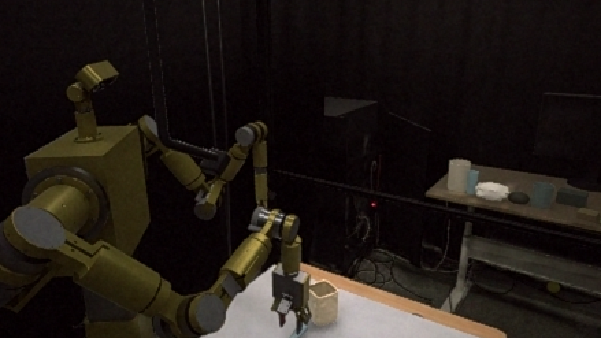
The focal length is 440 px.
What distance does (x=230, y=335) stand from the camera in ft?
4.252

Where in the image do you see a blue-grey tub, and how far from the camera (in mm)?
(540, 189), 1983 mm

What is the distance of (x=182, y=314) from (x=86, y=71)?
21.87 inches

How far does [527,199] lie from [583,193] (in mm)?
235

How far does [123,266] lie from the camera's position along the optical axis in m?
0.765

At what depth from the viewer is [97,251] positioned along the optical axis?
30.07 inches

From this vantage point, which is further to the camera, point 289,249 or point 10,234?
point 289,249

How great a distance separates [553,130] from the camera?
7.480 ft

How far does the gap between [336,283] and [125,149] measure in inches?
34.74

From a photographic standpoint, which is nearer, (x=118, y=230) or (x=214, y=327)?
(x=214, y=327)

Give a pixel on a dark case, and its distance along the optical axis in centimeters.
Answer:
(561, 197), 204.9 centimeters

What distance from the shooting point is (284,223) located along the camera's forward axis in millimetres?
1046

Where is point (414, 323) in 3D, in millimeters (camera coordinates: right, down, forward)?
(344, 470, 1350)

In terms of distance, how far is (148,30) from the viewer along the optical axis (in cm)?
59.5

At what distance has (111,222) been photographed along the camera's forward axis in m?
0.986

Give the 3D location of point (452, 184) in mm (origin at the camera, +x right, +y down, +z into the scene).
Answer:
(749, 75, 2211)

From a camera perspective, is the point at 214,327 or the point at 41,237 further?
the point at 214,327

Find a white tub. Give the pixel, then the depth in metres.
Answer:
(459, 174), 2.179 metres

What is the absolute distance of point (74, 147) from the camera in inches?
39.60

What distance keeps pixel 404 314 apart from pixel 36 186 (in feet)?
3.565
